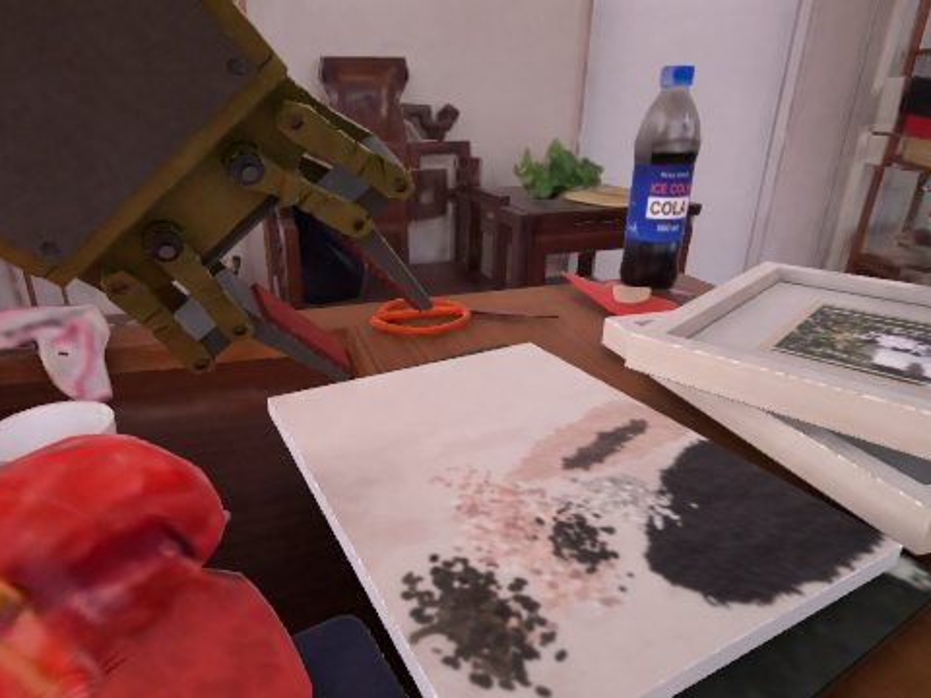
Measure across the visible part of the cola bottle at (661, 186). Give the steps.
Actual size ≈ 5.8 cm
Edge pixels: (632, 181), (690, 191)
Size in the image = sqrt((690 - 632)^2 + (191 - 181)^2) = 59 px
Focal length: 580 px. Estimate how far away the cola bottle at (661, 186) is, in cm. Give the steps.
Distance = focal length * actual size / size in the image = 580 * 5.8 / 59 = 57.0 cm
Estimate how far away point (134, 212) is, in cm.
16.3
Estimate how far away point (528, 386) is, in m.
0.382
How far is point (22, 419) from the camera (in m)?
0.390
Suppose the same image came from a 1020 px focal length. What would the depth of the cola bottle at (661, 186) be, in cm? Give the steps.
Distance = focal length * actual size / size in the image = 1020 * 5.8 / 59 = 100.3 cm
